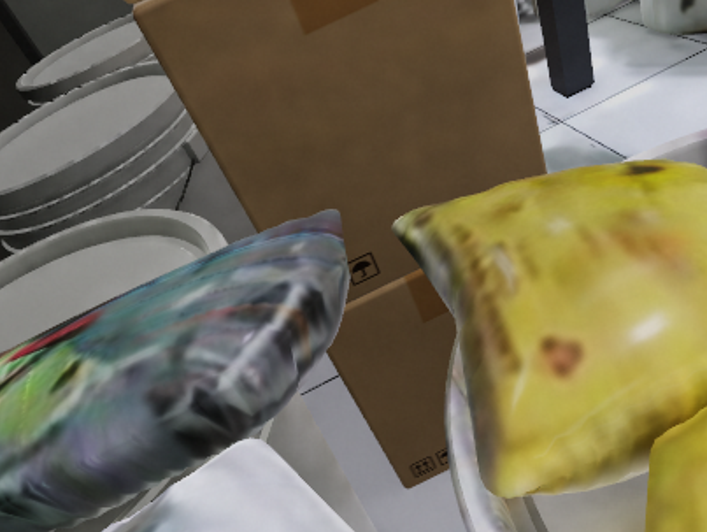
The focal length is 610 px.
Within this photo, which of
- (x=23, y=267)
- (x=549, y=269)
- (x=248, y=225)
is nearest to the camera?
(x=549, y=269)

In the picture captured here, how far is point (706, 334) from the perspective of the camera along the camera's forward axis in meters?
0.160

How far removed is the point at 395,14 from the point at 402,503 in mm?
467

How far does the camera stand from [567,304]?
176mm

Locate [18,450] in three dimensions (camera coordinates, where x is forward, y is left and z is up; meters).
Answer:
(0.231, 0.126, -0.070)

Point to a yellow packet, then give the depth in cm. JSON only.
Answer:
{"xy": [637, 341], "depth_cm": 16.2}

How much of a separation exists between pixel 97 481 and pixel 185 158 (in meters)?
0.515

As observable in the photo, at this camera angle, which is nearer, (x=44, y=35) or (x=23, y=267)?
(x=23, y=267)

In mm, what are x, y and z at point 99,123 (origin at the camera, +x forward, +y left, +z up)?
(716, 297, 166)

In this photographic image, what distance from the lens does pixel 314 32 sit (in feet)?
1.183

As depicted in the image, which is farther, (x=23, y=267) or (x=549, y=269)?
(x=23, y=267)

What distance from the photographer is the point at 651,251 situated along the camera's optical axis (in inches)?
7.00

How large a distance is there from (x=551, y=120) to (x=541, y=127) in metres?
0.025

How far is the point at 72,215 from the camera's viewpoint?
64.2 centimetres

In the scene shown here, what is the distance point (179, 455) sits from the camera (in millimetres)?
248

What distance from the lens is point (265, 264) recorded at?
0.263 m

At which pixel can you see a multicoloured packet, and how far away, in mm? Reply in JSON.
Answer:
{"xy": [46, 394], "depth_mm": 241}

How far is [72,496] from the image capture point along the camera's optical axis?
240 millimetres

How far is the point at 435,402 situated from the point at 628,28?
101.3 cm
